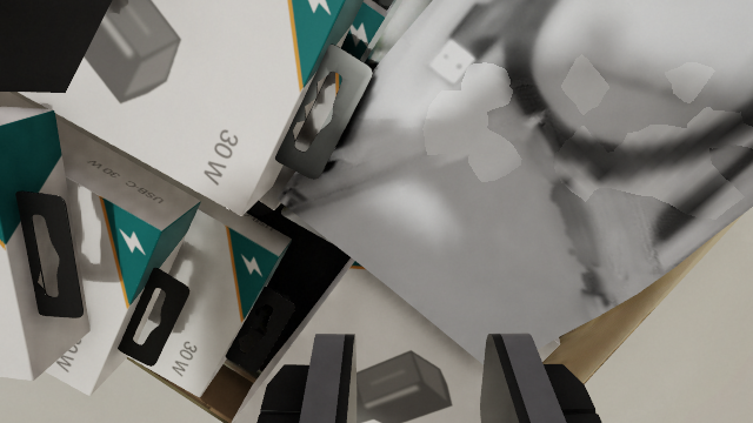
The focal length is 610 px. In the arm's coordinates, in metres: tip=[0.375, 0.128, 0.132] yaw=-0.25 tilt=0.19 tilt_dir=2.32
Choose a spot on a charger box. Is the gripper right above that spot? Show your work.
Charger box: pixel (144, 248)
Where the gripper would land: (455, 167)
Offset right in the image: about -0.124 m
Offset up in the image: about -0.036 m
Image right, in the arm's axes = (cos(yaw), sin(yaw)) = (cos(-0.25), sin(-0.25)) = (0.969, -0.247)
Image up, in the arm's axes = (-sin(yaw), cos(yaw)) = (0.247, 0.969)
Move = offset right * image right + offset up * image up = -0.124 * (0.969, -0.247) + (-0.036) * (0.247, 0.969) = (-0.129, -0.004) m
New position = tip + move = (0.375, 0.128) + (-0.129, -0.004) = (0.246, 0.124) m
Length of the move = sqrt((-0.129)^2 + (-0.004)^2) = 0.129 m
Lined up (within 0.02 m)? 0.129 >= 0.02, so no
